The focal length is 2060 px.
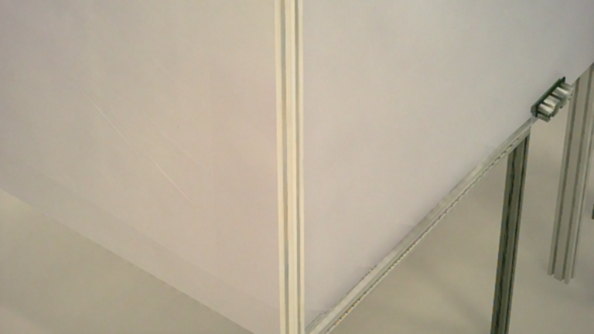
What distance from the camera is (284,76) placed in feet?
10.07

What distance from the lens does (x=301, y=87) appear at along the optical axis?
10.126ft

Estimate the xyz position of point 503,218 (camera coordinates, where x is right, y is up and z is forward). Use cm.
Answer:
(42.6, -10.6, 425.0)

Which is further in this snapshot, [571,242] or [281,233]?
[571,242]

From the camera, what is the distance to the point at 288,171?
3.19 m

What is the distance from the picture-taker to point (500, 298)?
4.42 meters

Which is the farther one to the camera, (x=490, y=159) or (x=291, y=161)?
(x=490, y=159)

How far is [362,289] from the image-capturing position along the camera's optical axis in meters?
3.66

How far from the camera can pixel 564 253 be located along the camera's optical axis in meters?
4.59

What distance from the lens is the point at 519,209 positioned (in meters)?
4.23

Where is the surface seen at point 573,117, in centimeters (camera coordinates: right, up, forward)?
(58.1, 10.5, 433.1)

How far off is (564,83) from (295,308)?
884mm

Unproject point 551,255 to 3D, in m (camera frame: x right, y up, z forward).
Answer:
(0.569, -0.198, 4.623)

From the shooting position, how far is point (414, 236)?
3.75 m

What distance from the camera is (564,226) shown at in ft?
14.88

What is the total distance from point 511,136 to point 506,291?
552 millimetres

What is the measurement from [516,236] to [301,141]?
122.6cm

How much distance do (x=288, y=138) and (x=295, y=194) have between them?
4.88 inches

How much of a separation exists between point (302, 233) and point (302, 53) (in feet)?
1.25

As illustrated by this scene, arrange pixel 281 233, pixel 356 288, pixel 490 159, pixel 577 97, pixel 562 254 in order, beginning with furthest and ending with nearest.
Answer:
pixel 562 254 > pixel 577 97 > pixel 490 159 > pixel 356 288 > pixel 281 233

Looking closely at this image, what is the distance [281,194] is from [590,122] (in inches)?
49.06

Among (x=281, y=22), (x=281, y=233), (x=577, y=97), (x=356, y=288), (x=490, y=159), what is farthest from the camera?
(x=577, y=97)

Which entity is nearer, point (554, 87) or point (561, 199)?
point (554, 87)
